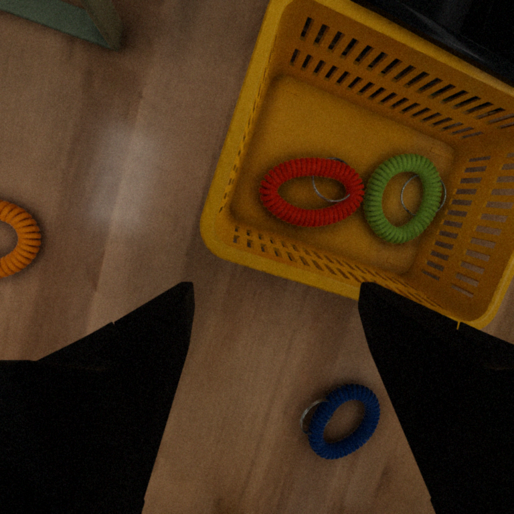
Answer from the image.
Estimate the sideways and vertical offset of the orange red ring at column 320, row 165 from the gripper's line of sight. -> 32 mm to the right and 25 mm up
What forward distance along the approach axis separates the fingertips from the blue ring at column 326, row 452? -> Approx. 66 mm
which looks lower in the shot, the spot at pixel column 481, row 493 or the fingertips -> The spot at pixel column 481, row 493
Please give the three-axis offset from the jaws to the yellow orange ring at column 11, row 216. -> 132 mm to the left, 5 mm up and 77 mm forward
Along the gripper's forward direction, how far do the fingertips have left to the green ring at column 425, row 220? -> Approx. 104 mm
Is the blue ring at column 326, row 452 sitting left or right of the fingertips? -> Right
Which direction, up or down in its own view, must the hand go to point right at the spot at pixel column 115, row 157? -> Up
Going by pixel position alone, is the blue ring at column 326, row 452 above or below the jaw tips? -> Below
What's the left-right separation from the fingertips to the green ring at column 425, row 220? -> 96 mm to the right
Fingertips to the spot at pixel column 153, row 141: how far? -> Approx. 128 mm
